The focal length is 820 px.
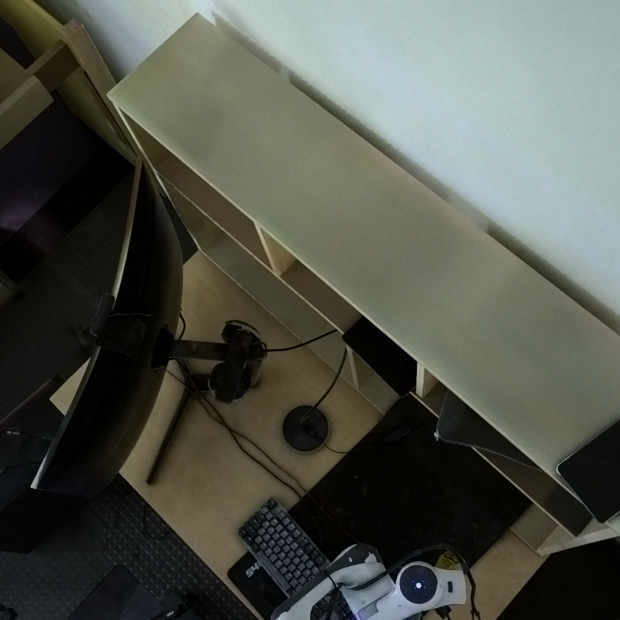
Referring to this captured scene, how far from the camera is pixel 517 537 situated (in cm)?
197.6

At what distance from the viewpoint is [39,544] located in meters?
2.87

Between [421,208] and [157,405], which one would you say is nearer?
[421,208]

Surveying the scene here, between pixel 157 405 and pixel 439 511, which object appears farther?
pixel 157 405

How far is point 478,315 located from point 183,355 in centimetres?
75.1

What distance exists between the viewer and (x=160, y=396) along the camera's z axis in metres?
2.19

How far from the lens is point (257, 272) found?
225.9 centimetres

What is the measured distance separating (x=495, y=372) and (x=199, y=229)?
110.0 centimetres

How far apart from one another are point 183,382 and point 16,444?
67.0 cm

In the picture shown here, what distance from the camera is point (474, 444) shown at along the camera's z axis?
1.50 m

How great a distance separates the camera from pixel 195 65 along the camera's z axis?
1.60 meters

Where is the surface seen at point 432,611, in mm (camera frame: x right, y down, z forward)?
(290, 717, 1945)

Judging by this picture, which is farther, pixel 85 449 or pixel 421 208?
pixel 85 449

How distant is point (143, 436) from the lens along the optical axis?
7.093 ft

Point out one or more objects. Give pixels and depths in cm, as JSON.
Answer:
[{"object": "webcam", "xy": [126, 337], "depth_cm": 167.7}, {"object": "black headphones", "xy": [233, 379], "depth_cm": 187.5}, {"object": "curved monitor", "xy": [91, 433], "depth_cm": 166.1}, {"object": "black gooseneck microphone", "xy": [292, 429], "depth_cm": 210.2}]

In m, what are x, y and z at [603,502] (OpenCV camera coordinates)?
(0.449, 0.295, 1.249)

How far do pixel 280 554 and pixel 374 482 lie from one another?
0.29 metres

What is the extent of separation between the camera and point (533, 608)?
2.62 meters
